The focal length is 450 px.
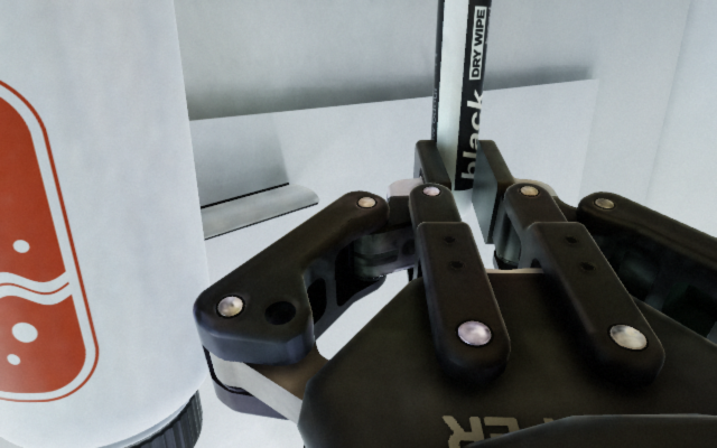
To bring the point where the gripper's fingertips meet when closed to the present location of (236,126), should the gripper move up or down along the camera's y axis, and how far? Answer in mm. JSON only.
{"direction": "up", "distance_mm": 75}

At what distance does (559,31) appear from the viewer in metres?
0.877

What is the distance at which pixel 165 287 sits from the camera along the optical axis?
16.3cm

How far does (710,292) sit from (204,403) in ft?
1.704

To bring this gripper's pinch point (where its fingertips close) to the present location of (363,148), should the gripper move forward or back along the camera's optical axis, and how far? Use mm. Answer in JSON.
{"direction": "forward", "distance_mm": 404}

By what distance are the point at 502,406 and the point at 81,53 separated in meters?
0.136

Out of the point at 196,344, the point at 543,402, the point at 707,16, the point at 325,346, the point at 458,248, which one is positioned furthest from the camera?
the point at 707,16

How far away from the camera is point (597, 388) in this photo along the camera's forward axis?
0.243 ft

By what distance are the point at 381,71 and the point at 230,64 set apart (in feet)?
0.700

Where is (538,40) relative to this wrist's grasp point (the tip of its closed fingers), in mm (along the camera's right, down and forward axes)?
(295, -313, 663)

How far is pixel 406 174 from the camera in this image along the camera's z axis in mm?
643

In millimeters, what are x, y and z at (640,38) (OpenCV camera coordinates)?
(714, -470, 1150)

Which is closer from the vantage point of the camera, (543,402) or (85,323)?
(543,402)

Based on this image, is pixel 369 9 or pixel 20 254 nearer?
pixel 20 254

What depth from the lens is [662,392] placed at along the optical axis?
0.240 ft

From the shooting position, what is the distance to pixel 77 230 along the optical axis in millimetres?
137

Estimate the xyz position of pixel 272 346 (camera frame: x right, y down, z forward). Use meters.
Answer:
(-0.016, 0.022, 0.083)

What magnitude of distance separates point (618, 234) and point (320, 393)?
8.5cm

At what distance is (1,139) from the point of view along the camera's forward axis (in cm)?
12.2

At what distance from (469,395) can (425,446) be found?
0.039 ft

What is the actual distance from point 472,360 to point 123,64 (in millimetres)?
128

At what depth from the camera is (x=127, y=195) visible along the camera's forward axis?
14.4 centimetres

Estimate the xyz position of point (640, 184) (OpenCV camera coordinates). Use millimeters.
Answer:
(907, -128, 1461)

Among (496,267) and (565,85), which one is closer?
(496,267)

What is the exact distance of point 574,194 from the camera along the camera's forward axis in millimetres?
1073

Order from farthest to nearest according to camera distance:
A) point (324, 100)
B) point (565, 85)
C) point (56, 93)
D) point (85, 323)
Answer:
point (565, 85) → point (324, 100) → point (85, 323) → point (56, 93)

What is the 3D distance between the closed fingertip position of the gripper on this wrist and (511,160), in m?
0.713
